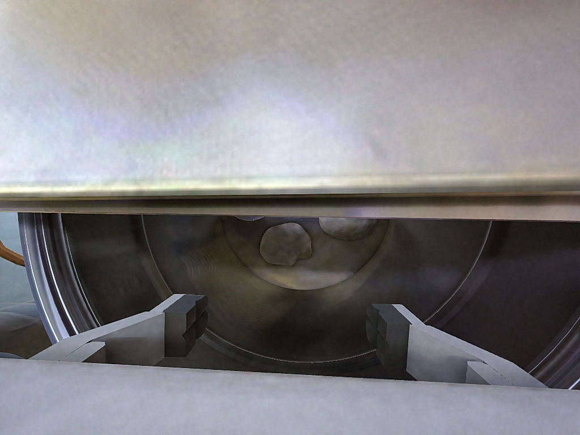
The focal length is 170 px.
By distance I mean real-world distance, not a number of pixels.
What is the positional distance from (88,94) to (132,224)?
183 mm

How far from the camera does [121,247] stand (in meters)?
0.223

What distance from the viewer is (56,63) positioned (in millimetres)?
119

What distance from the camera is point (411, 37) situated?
95mm

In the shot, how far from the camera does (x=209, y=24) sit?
0.355 feet

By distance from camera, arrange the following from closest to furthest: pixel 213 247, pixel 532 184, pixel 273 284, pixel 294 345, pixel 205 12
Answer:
pixel 532 184 → pixel 205 12 → pixel 294 345 → pixel 213 247 → pixel 273 284

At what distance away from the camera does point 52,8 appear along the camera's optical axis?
0.122 metres

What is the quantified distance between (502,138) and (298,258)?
0.414 m

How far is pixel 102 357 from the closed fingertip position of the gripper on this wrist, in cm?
6.3

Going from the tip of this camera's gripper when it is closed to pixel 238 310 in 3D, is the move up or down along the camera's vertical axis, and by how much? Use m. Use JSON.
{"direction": "down", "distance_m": 0.117}

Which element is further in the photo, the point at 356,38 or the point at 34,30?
the point at 34,30

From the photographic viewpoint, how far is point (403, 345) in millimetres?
66

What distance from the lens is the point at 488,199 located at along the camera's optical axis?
0.100 meters

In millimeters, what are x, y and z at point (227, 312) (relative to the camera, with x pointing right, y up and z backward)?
(-103, -157, -289)

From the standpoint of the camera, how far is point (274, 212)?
0.369 ft

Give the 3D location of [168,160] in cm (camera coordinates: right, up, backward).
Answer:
(-7.4, 3.5, -10.7)

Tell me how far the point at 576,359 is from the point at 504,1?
21.2 centimetres

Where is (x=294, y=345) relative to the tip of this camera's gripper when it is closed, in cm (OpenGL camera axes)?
(0.8, -13.6, -16.4)

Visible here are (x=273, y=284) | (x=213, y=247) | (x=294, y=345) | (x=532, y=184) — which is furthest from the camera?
(x=273, y=284)

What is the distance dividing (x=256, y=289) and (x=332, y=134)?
39.5 cm

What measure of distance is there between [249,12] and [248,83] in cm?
4.5

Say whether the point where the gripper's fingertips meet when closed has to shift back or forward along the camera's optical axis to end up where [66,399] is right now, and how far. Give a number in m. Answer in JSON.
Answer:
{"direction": "back", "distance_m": 0.057}

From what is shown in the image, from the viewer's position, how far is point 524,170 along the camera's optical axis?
86 mm

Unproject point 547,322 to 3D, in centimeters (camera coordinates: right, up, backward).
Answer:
(18.8, -7.7, -12.8)

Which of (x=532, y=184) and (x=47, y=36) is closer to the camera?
(x=532, y=184)
